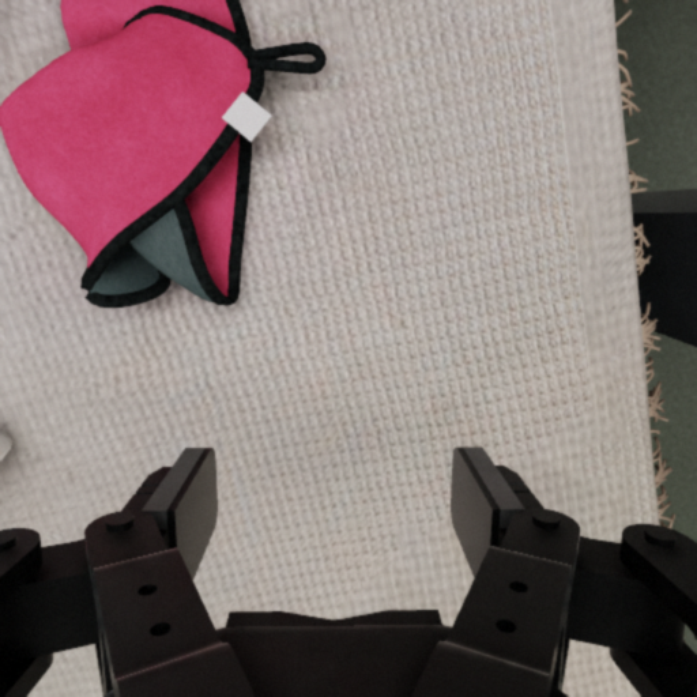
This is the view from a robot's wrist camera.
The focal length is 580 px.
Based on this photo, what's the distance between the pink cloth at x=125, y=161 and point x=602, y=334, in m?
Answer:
0.326 m
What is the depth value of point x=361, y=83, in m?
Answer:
0.364 m
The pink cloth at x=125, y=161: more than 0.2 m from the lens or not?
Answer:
yes
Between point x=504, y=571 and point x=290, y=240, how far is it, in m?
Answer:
0.324 m
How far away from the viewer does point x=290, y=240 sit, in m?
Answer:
0.386 m
